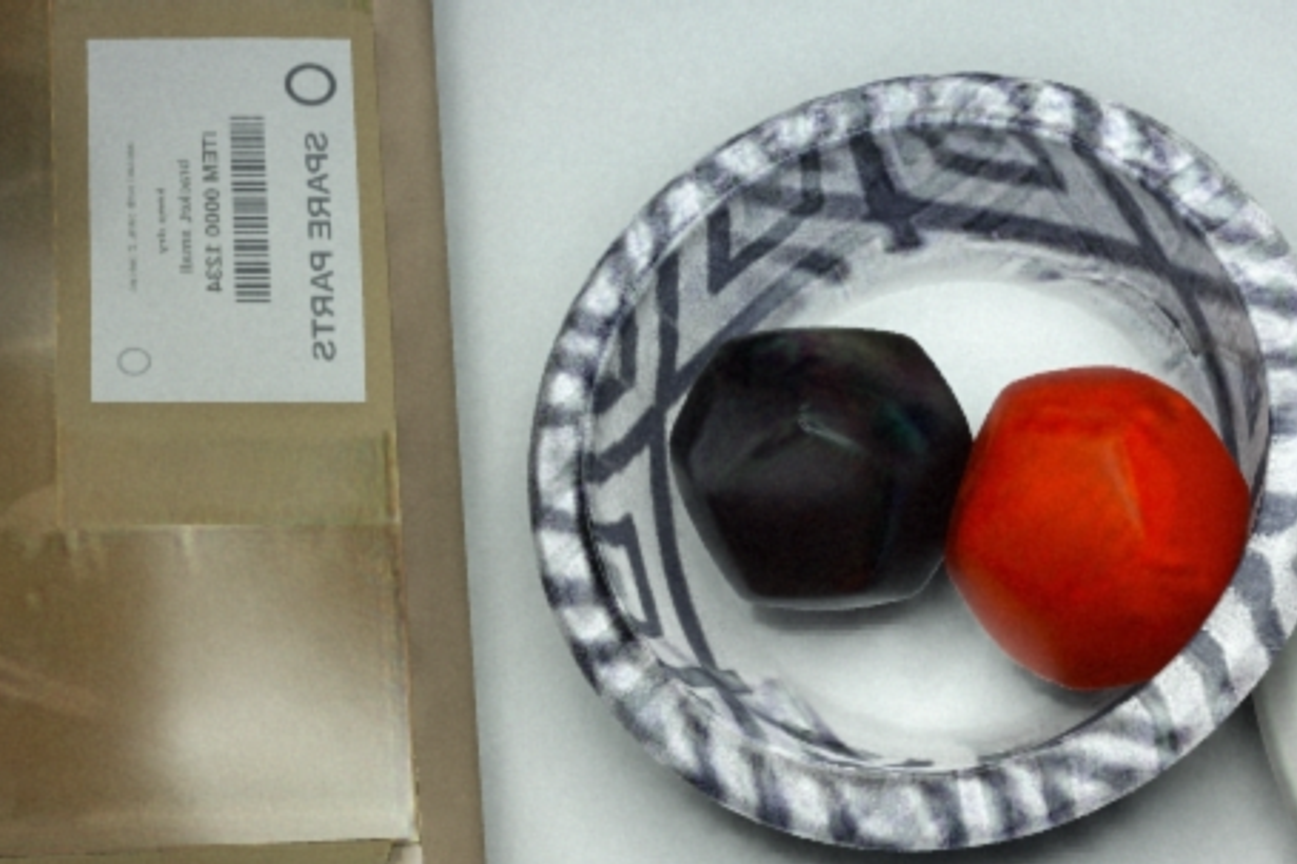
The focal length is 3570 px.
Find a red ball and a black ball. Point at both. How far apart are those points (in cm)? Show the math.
Red ball: at (1141, 494), depth ≈ 62.8 cm
Black ball: at (859, 500), depth ≈ 64.4 cm
Gap in the image plane ≈ 4.9 cm
Depth gap = 64.4 − 62.8 = 1.6 cm
Straight-line distance = √(gap in the image plane² + depth gap²) = √(4.9² + 1.6²) = 5.2 cm
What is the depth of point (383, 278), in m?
0.679
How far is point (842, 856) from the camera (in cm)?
67.2
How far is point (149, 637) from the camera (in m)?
0.644
